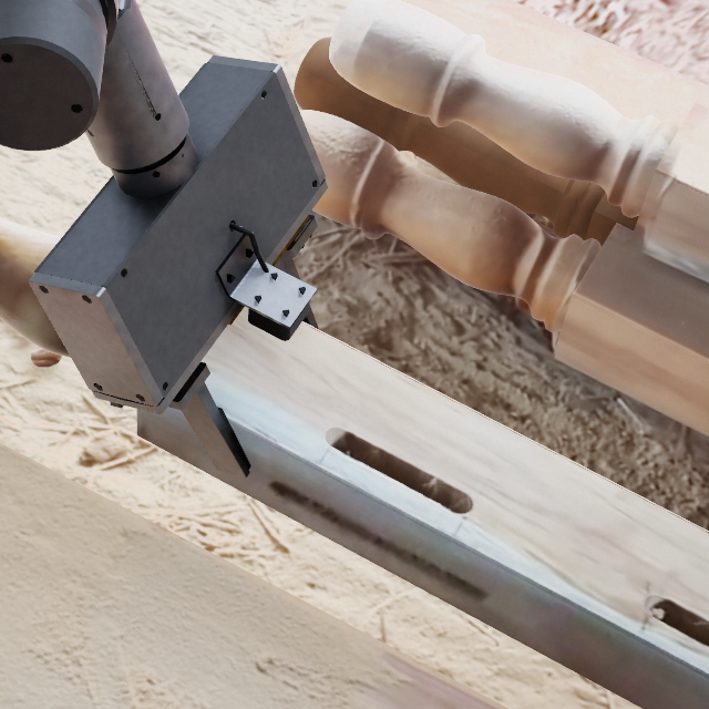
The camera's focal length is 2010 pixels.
[request] What's the distance to point (419,55) from the camera position?
[reply] The estimated depth of point (419,55) from the camera is 48.4 inches.
[request] How far apart are point (20,226) and point (330,686) in real space, point to point?
[reply] Taking depth into account, point (20,226) and point (330,686) are 12.0 inches apart.
[request] Tell me the distance between the camera and point (257,692).
[reply] The distance from the camera to point (257,692) is 41.5 inches.
[request] Less than 68 inches between the lens and point (277,464)?
[reply] yep
